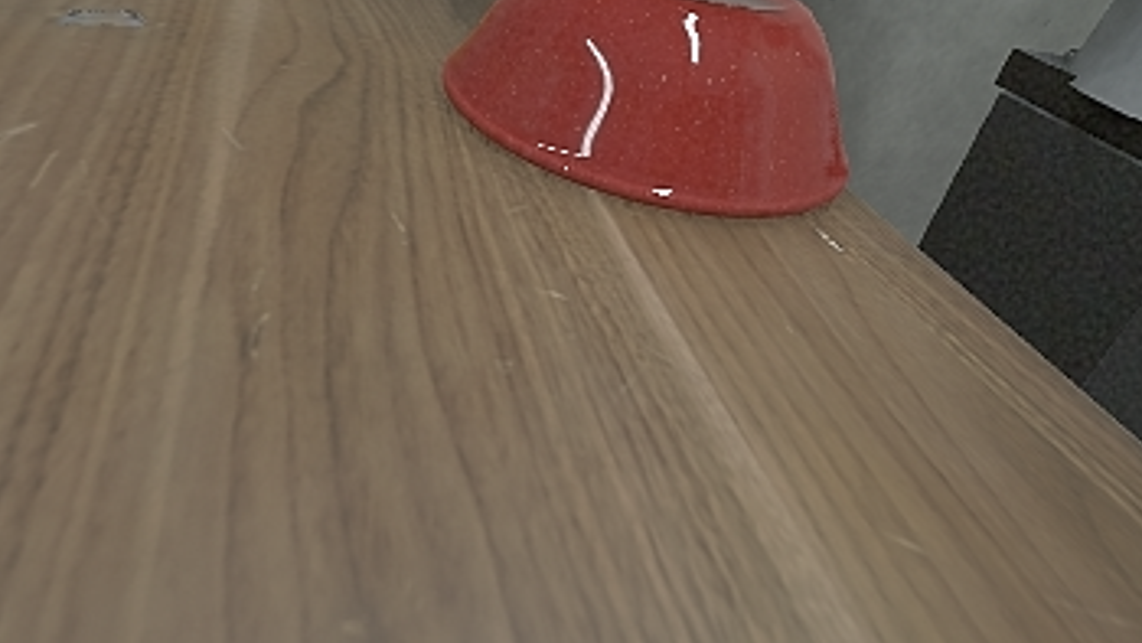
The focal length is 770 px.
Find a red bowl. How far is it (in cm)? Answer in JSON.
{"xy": [696, 79], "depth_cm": 23.5}
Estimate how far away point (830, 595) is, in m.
0.129
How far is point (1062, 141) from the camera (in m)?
0.445
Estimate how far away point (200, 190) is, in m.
0.193
